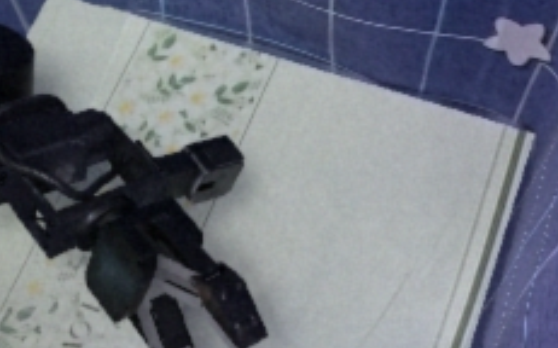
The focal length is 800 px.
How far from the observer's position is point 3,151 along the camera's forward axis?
526mm

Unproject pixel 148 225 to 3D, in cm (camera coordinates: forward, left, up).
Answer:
(53.0, 8.8, -3.5)

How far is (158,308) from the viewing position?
0.551m

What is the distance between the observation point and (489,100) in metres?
0.887

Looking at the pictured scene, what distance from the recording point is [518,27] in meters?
0.774

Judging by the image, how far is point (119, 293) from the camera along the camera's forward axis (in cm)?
53.9

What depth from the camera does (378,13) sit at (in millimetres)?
803

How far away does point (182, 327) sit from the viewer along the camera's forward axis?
1.841ft

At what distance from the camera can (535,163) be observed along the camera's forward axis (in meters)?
0.850

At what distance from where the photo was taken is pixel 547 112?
0.826m
